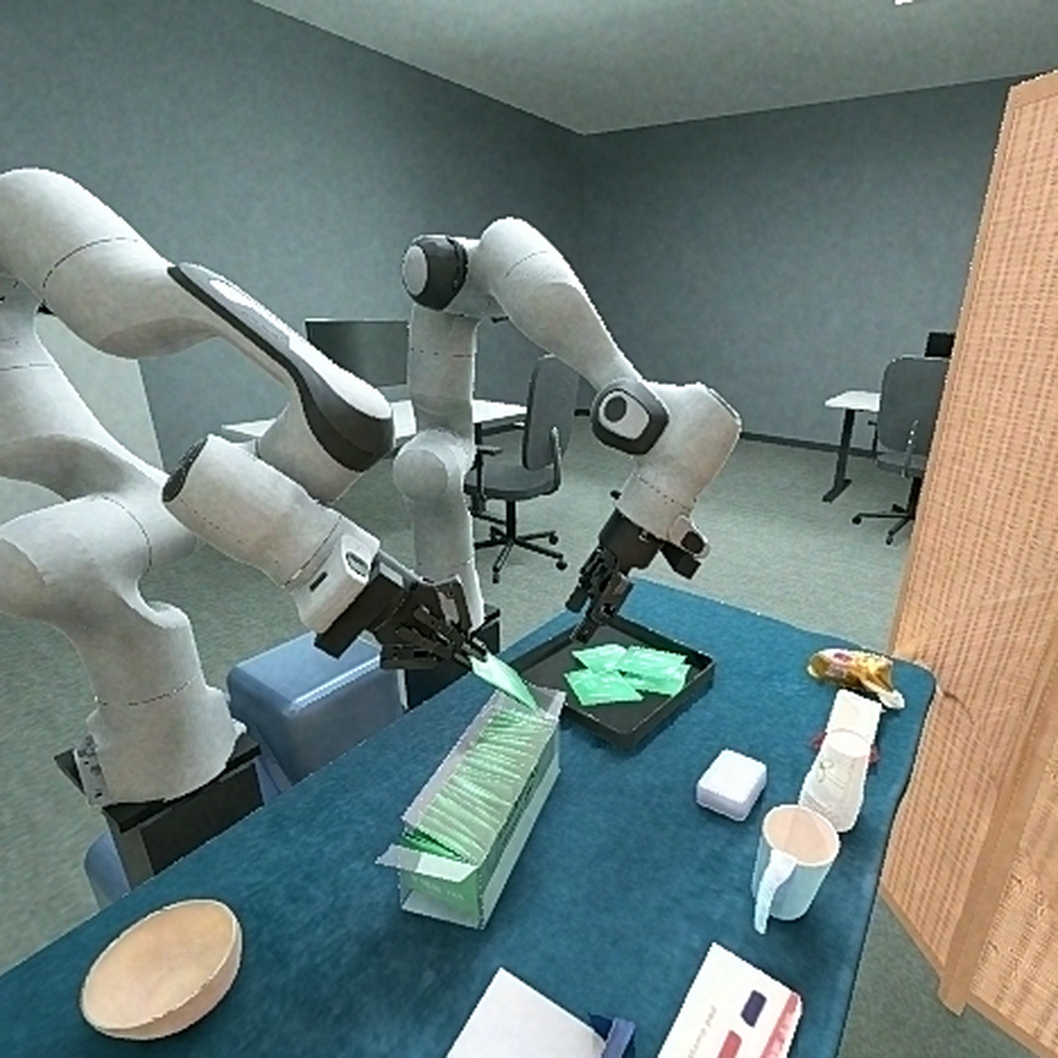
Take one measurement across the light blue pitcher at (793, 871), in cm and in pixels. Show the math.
True size ~ 7.3 cm
Endpoints: (755, 864), (822, 877)
Apparent size = sqrt((822 - 755)**2 + (877 - 864)**2) = 68 px
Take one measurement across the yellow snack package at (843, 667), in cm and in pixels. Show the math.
True size ~ 13.7 cm
Endpoints: (809, 661), (890, 676)
Apparent size = sqrt((890 - 809)**2 + (676 - 661)**2) = 82 px
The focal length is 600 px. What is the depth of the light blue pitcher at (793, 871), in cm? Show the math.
Distance = focal length * true size / apparent size = 600 * 7.3 / 68 = 64.4 cm
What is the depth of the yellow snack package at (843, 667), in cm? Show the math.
Distance = focal length * true size / apparent size = 600 * 13.7 / 82 = 100.2 cm
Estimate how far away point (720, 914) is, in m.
0.66
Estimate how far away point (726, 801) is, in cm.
77.5
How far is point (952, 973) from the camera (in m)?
1.23
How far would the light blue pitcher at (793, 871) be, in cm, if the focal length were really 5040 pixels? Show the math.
Distance = focal length * true size / apparent size = 5040 * 7.3 / 68 = 541.1 cm
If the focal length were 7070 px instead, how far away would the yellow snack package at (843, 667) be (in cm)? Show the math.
Distance = focal length * true size / apparent size = 7070 * 13.7 / 82 = 1181.2 cm
